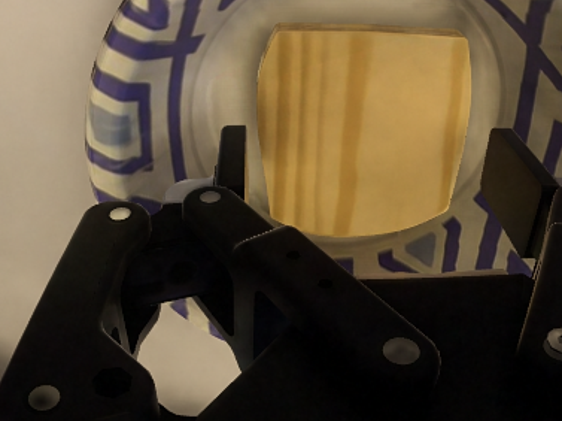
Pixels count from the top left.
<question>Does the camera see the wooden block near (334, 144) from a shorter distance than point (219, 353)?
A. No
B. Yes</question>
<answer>B</answer>
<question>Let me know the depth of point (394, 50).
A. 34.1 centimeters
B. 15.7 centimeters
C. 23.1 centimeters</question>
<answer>B</answer>
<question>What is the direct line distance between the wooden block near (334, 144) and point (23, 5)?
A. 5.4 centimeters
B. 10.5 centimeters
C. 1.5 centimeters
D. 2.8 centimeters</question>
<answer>B</answer>
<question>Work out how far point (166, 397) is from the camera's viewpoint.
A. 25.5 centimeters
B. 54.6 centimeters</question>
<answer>A</answer>
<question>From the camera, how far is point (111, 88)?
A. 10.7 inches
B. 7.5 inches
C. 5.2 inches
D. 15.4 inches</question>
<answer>C</answer>
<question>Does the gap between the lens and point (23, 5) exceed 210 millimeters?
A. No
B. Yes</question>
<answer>A</answer>
